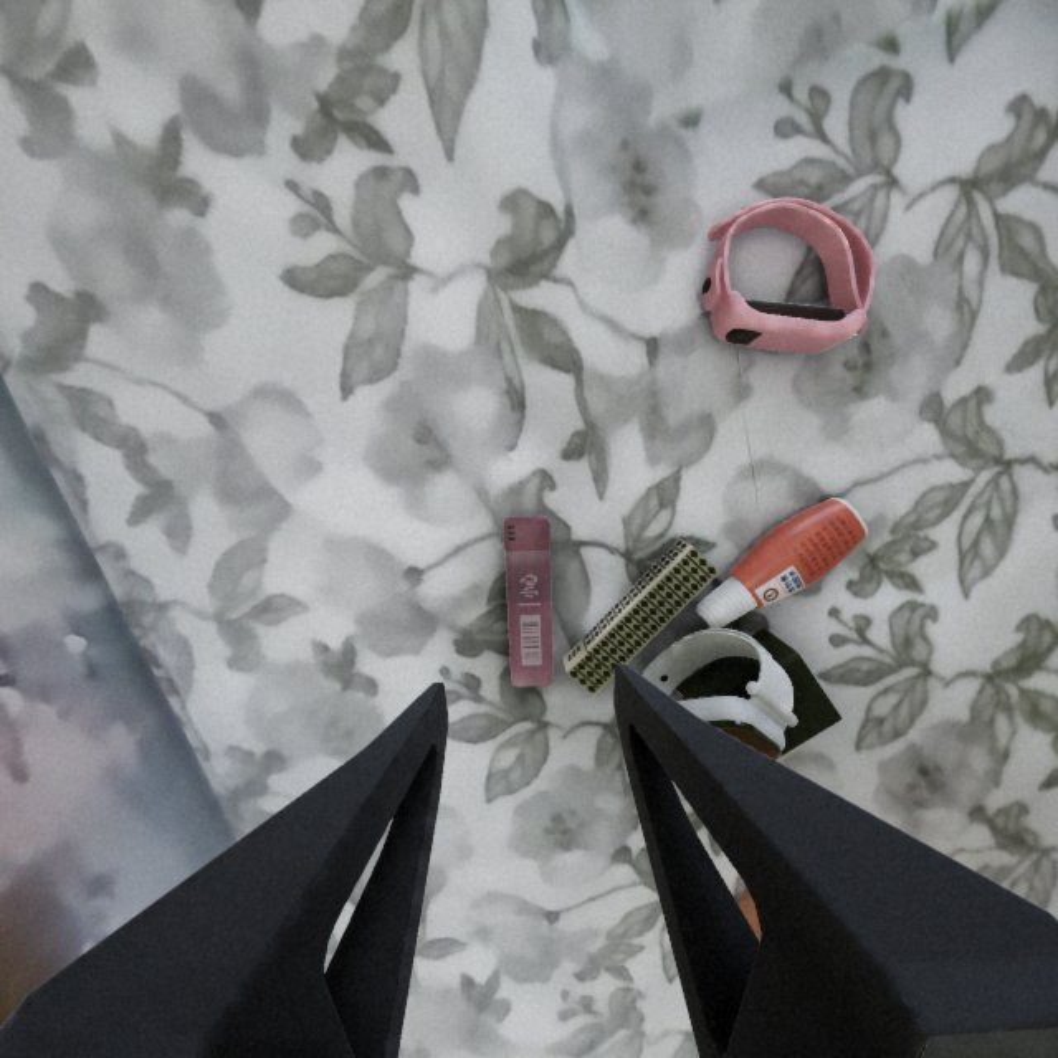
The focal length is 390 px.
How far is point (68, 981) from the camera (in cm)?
3.4
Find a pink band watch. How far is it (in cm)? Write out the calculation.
Position in the image: (802, 222)
Opposite edges: (711, 265), (874, 285)
Apparent size = sqrt((874 - 711)**2 + (285 - 265)**2) = 164 px
Actual size ~ 6.1 cm
Depth = focal length * actual size / apparent size = 390 * 6.1 / 164 = 14.5 cm
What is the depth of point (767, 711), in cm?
14.0
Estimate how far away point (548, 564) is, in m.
0.17
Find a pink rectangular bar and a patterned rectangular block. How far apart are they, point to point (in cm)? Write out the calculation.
Pink rectangular bar: at (534, 609), depth ~ 17.3 cm
Patterned rectangular block: at (691, 571), depth ~ 16.6 cm
Offset in the image plane ~ 7.0 cm
Depth offset = 17.3 - 16.6 = 0.7 cm
Total distance = sqrt(offset in the image plane**2 + depth offset**2) = sqrt(7.0**2 + 0.7**2) = 7.0 cm
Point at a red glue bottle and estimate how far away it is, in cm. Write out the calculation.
Position in the image: (820, 524)
Opposite edges: (748, 590), (856, 509)
Apparent size = sqrt((856 - 748)**2 + (590 - 509)**2) = 135 px
Actual size ~ 5.4 cm
Depth = focal length * actual size / apparent size = 390 * 5.4 / 135 = 15.6 cm
